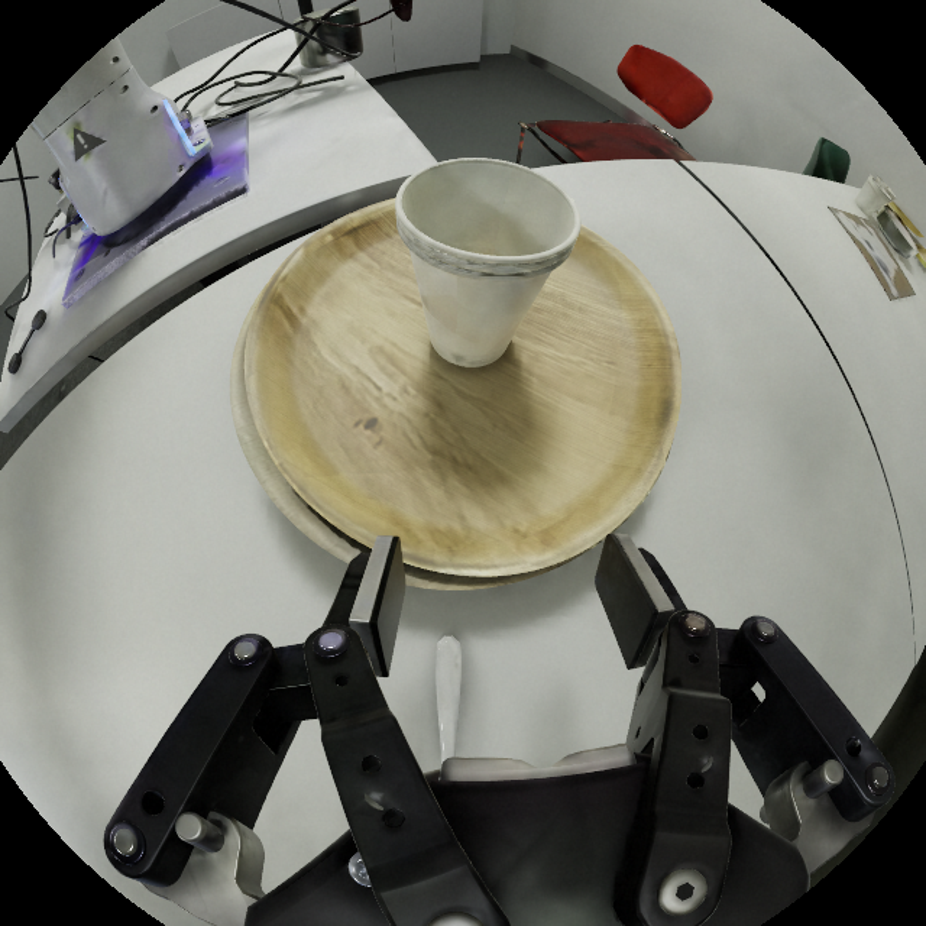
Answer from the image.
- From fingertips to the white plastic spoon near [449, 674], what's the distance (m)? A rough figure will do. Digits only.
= 0.12
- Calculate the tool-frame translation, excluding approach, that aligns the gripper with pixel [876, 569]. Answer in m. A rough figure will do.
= right by 0.41, then down by 0.11
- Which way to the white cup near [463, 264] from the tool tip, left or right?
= left
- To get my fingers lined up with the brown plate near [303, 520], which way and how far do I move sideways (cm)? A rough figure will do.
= left by 9
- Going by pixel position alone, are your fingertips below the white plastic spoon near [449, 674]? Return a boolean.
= False
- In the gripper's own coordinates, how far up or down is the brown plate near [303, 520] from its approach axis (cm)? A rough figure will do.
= down by 2
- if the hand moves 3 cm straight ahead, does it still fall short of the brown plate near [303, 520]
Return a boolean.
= True
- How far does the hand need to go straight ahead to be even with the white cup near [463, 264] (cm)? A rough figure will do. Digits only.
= 4
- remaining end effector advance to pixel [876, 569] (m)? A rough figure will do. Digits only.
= 0.05
